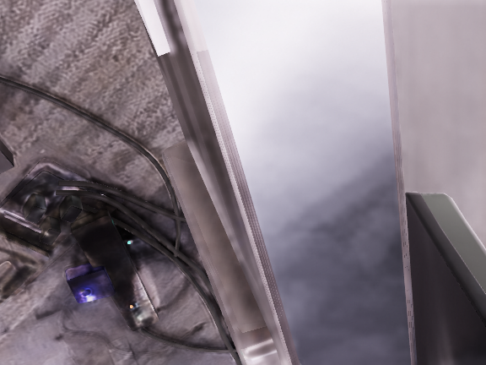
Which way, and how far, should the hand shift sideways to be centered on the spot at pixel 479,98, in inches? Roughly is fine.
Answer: right by 3 in
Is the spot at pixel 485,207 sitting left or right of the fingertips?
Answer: right
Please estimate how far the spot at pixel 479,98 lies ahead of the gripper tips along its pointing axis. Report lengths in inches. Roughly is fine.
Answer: 2 in
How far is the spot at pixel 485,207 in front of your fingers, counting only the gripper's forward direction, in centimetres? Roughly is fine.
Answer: 7 cm
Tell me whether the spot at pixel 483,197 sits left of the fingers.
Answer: nope
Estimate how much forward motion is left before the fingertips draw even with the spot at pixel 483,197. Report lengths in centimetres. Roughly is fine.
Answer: 6 cm
